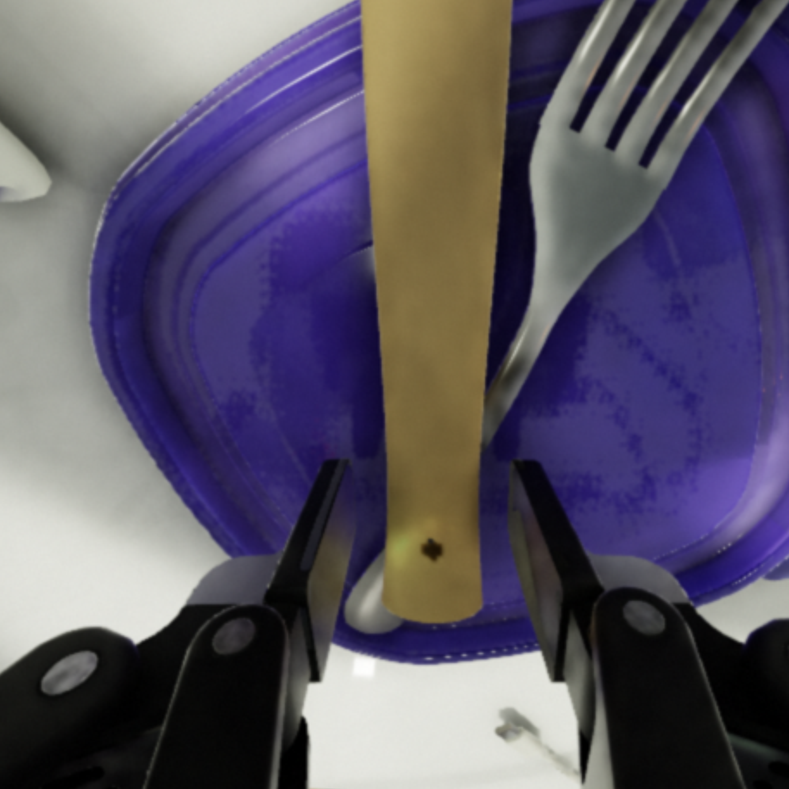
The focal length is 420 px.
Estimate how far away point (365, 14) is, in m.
0.061
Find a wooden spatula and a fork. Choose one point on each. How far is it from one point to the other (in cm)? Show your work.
Wooden spatula: at (422, 157), depth: about 6.7 cm
Fork: at (582, 199), depth: about 7.7 cm
Difference across the image: about 2.9 cm
Depth difference = 7.7 - 6.7 = 1.0 cm
Total distance = sqrt(difference across the image^2 + depth difference^2) = sqrt(2.9^2 + 1.0^2) = 3.1 cm
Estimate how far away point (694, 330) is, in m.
0.094
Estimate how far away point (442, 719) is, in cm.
17.5
